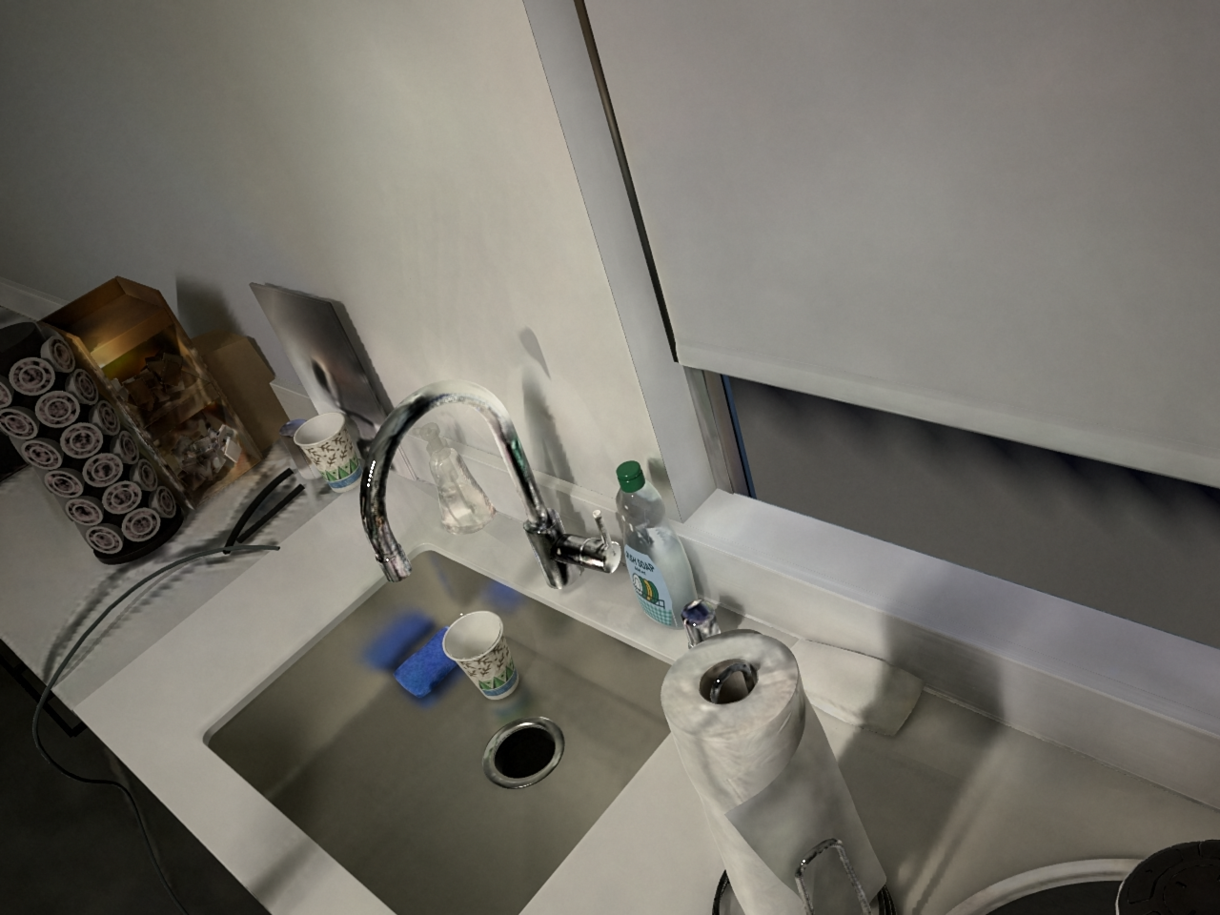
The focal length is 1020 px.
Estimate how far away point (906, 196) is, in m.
0.83
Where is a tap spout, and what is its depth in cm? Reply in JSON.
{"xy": [369, 498], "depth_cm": 108.6}
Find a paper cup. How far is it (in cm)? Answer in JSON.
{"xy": [468, 640], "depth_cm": 148.6}
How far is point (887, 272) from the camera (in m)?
0.89
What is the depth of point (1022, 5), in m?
0.68
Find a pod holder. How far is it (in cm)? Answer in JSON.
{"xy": [43, 389], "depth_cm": 153.9}
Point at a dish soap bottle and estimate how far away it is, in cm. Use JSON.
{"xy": [643, 519], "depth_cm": 116.9}
